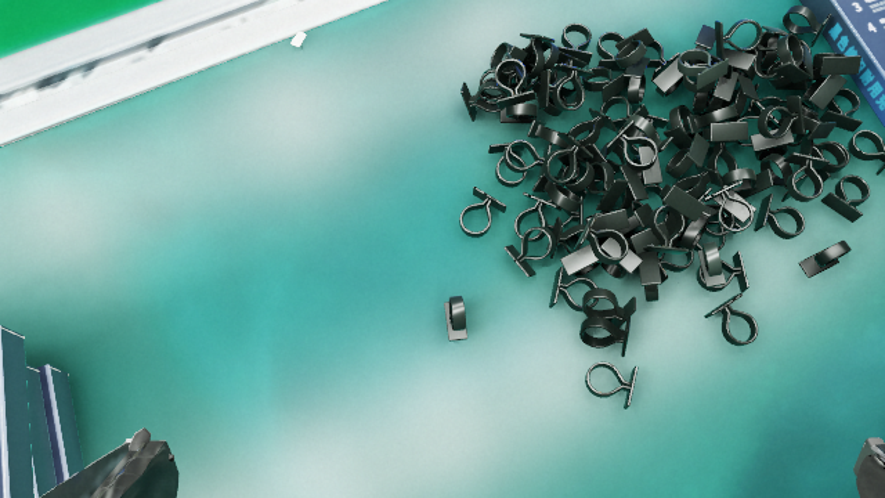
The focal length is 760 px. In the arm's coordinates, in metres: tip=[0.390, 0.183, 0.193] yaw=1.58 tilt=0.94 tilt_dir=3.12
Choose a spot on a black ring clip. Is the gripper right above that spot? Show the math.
Black ring clip: pixel (858, 151)
Going straight down, the gripper lands: below the picture
Offset right in the picture ≈ 0.169 m
Offset up in the picture ≈ 0.136 m
Picture right, in the arm's axes = (cos(yaw), sin(yaw)) = (cos(1.58), sin(1.58)) = (-0.009, 1.000)
Picture up, in the arm's axes = (-sin(yaw), cos(yaw)) = (-1.000, -0.009)
Move = offset right · picture right + offset up · picture up = 0.169 · (-0.009, 1.000) + 0.136 · (-1.000, -0.009) = (-0.138, 0.168) m
Goal = tip + move = (0.390, 0.183) + (-0.138, 0.168) = (0.252, 0.351) m
Distance to move = √((-0.138)² + 0.168²) = 0.217 m
Lined up (within 0.02 m)? 0.217 ≥ 0.02, so no
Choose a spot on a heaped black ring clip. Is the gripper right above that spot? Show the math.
Heaped black ring clip: pixel (819, 97)
Going straight down, the gripper lands: below the picture
Offset right in the picture ≈ 0.151 m
Offset up in the picture ≈ 0.156 m
Picture right, in the arm's axes = (cos(yaw), sin(yaw)) = (cos(1.58), sin(1.58)) = (-0.009, 1.000)
Picture up, in the arm's axes = (-sin(yaw), cos(yaw)) = (-1.000, -0.009)
Move = offset right · picture right + offset up · picture up = 0.151 · (-0.009, 1.000) + 0.156 · (-1.000, -0.009) = (-0.157, 0.150) m
Goal = tip + move = (0.390, 0.183) + (-0.157, 0.150) = (0.233, 0.333) m
Distance to move = √((-0.157)² + 0.150²) = 0.217 m
Lined up (within 0.02 m)? 0.217 ≥ 0.02, so no
